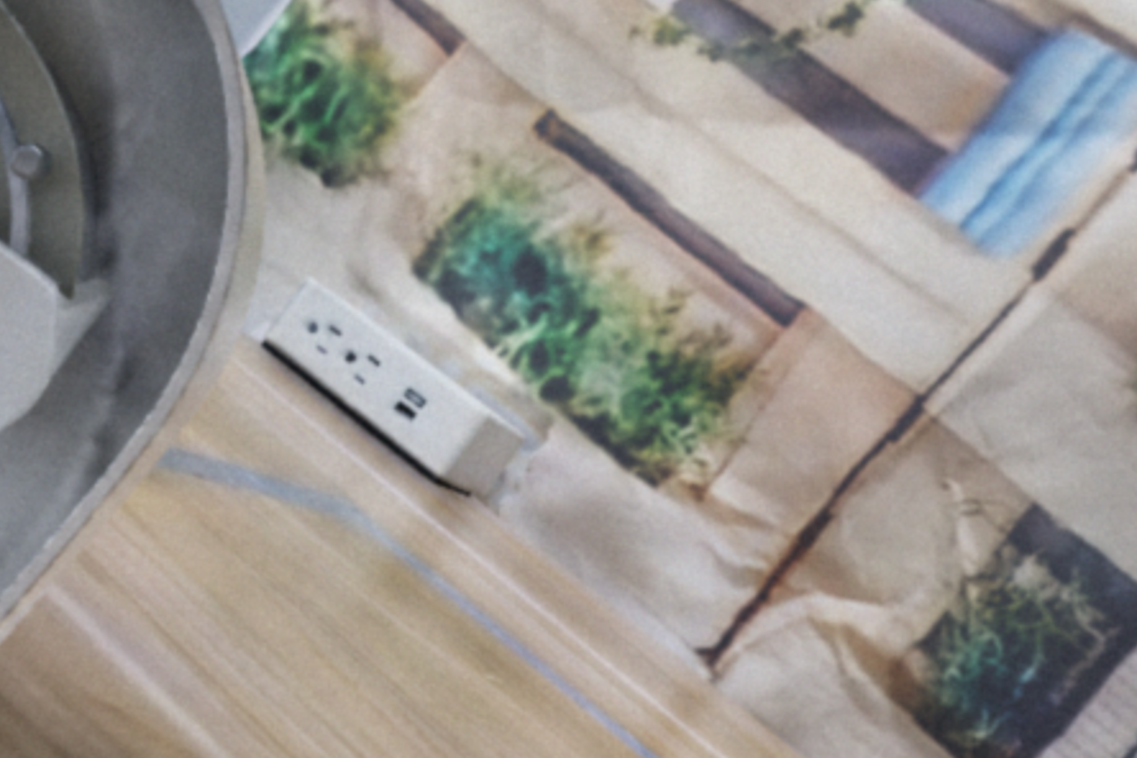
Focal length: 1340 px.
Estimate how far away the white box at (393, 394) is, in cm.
75.4
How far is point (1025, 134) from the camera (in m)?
0.70
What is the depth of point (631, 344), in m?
0.75
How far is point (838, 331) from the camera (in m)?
0.71
